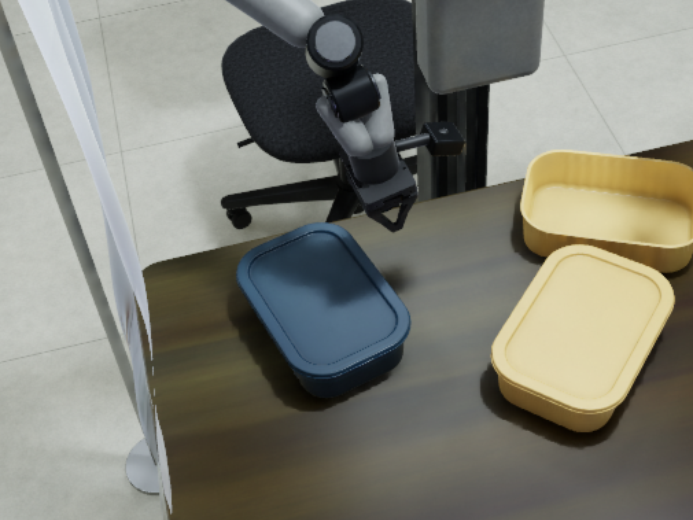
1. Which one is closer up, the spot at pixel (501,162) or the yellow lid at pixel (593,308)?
the yellow lid at pixel (593,308)
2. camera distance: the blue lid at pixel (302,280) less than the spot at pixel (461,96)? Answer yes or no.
yes
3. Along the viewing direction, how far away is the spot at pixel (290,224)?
8.8 feet
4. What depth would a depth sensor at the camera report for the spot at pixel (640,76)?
9.7 feet
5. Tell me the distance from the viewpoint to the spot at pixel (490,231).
5.3 feet
